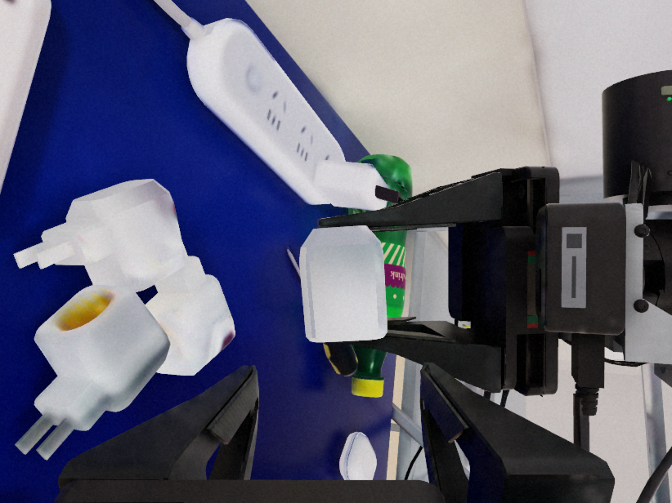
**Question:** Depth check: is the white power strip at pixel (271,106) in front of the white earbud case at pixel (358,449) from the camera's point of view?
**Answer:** yes

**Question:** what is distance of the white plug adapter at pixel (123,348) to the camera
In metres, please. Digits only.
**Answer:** 0.243

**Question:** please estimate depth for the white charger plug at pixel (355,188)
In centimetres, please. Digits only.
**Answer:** 40.3

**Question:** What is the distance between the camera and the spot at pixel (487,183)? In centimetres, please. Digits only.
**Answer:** 22.2

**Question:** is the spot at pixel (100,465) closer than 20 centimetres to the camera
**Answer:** yes

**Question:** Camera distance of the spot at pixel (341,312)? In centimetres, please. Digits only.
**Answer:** 21.4

